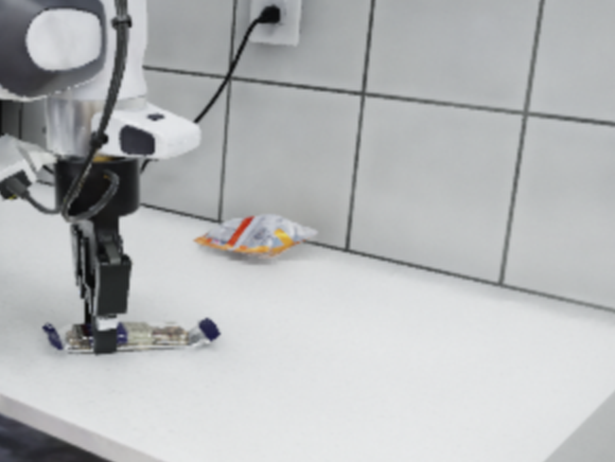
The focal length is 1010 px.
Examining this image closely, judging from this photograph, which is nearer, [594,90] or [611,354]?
[611,354]

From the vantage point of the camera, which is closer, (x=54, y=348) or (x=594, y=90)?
(x=54, y=348)

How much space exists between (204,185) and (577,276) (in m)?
0.516

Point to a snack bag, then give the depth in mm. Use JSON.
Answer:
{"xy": [272, 232], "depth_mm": 1235}

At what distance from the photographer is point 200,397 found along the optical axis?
0.809m

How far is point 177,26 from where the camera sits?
55.15 inches

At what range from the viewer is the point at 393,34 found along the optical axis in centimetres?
124.2

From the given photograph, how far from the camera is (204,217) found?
4.680ft

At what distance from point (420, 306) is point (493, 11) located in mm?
344

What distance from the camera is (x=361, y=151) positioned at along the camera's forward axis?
128.7 cm

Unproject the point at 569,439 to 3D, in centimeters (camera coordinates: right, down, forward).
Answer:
(19.7, 15.9, 80.3)

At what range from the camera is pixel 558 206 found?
1.175 meters

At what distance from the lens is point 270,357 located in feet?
3.007

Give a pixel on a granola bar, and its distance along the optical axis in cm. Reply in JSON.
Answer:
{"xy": [141, 338], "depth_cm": 89.1}

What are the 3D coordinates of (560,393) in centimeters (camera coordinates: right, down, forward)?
(21.4, 14.0, 90.5)

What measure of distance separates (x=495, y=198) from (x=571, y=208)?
0.282 ft

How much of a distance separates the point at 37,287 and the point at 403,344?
387 mm

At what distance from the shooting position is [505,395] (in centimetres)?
88.6
